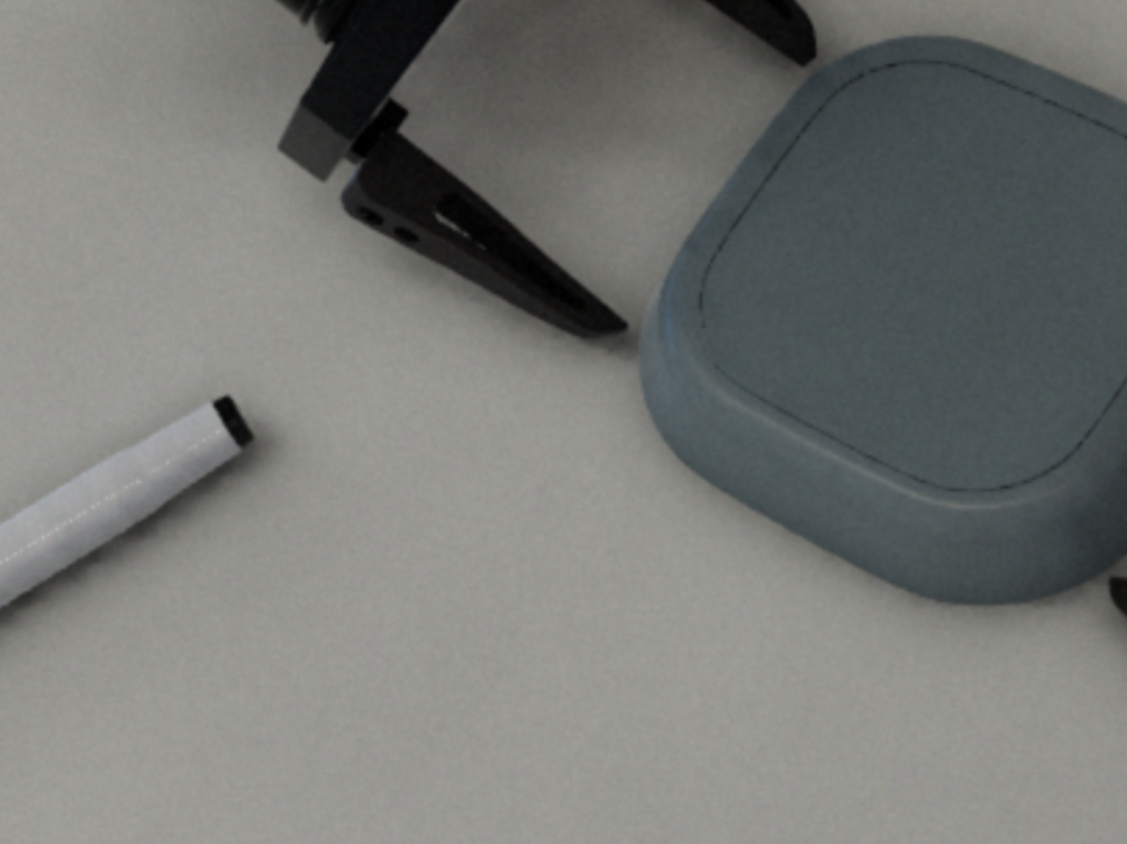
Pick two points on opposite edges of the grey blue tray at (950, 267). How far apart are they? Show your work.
True size ~ 12.5 cm
Edges: (823, 549), (1098, 89)
Size in pixels = sqrt((1098 - 823)**2 + (549 - 89)**2) = 536 px
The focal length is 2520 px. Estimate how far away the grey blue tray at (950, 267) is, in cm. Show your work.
Distance from the camera = focal length * true size / size in pixels = 2520 * 12.5 / 536 = 58.8 cm
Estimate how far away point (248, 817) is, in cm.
58.0
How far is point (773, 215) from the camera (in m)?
0.59
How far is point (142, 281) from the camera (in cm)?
66.1
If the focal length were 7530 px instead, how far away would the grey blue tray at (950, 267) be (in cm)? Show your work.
Distance from the camera = focal length * true size / size in pixels = 7530 * 12.5 / 536 = 175.6 cm
